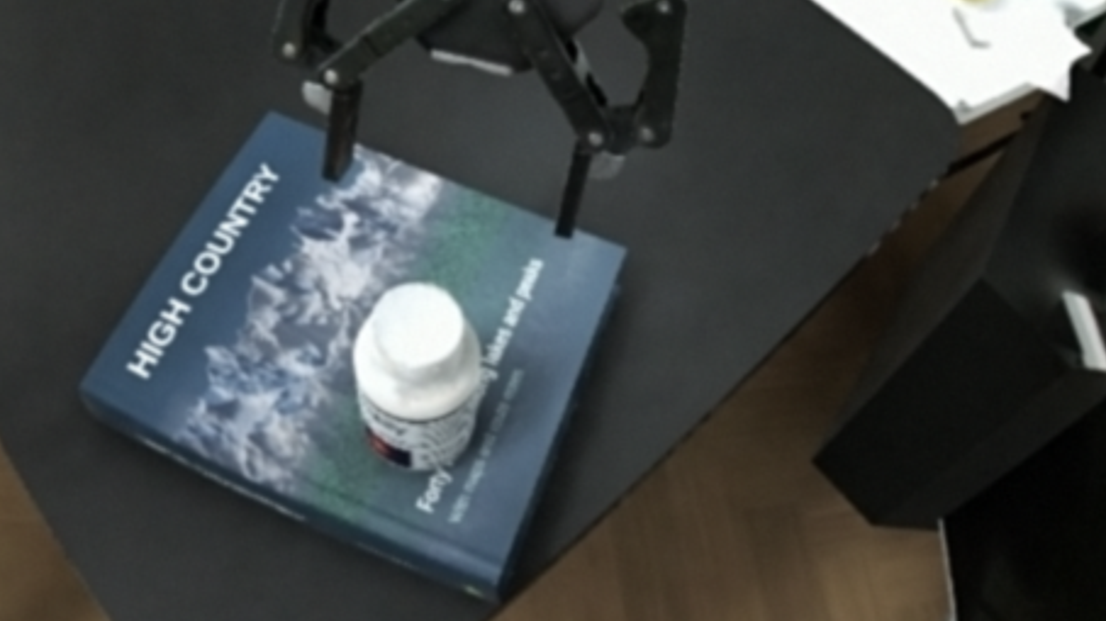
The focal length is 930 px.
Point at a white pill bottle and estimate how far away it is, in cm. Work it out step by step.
Pixel: (412, 439)
Edge pixels: (358, 395), (477, 392)
Size in the image = sqrt((477 - 358)^2 + (395 - 392)^2) = 119 px
Real size: about 5.2 cm
Distance = focal length * real size / size in the image = 930 * 5.2 / 119 = 40.6 cm
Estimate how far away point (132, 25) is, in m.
0.609
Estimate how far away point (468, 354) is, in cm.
37.9
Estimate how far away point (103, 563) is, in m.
0.389
